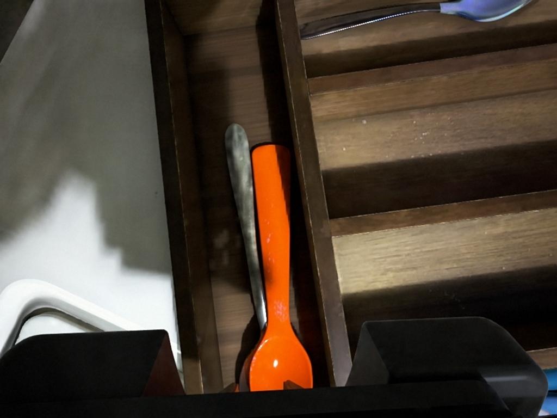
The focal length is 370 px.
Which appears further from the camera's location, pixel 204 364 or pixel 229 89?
pixel 229 89

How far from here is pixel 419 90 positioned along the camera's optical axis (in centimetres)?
19.3

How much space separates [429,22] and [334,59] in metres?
0.064

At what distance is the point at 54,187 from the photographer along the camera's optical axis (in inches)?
9.10

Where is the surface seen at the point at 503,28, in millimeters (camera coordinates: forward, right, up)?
(226, 139, 112)

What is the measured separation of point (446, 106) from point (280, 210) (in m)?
0.120

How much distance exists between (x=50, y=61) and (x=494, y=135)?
285mm

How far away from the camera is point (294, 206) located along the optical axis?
218 mm

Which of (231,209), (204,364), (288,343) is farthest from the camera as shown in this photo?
(231,209)

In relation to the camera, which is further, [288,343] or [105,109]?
[105,109]

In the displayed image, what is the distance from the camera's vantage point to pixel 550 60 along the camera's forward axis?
17.8 centimetres

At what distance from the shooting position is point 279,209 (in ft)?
0.681

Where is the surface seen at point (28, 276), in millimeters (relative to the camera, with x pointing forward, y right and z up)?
(231, -158, -42)

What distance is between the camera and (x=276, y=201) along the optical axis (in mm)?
209

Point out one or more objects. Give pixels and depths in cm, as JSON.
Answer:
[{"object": "small light blue spoon", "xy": [346, 23], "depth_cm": 22.3}, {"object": "metal spoon", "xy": [246, 211], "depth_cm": 20.6}, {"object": "orange spoon", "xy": [278, 342], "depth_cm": 19.7}]

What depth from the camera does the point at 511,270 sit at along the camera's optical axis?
209mm

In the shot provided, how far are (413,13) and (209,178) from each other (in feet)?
0.519

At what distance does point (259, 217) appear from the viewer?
0.207 meters
